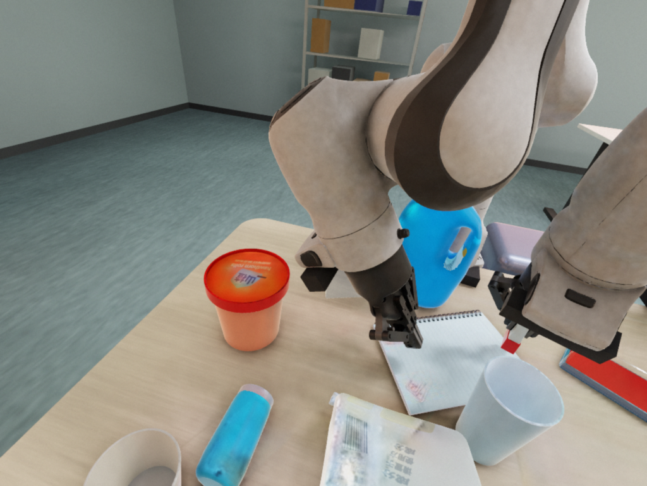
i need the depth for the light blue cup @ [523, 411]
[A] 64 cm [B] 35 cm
B
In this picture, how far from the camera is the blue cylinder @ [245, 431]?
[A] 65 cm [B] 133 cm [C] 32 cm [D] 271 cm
C
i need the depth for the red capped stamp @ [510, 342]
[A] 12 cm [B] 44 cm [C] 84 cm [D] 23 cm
B
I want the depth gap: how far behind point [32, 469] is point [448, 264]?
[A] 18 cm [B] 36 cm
A
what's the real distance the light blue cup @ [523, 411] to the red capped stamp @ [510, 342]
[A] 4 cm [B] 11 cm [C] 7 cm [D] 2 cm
B
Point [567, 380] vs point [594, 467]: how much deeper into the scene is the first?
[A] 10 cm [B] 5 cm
A
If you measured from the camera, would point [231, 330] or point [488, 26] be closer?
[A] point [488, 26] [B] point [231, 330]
A
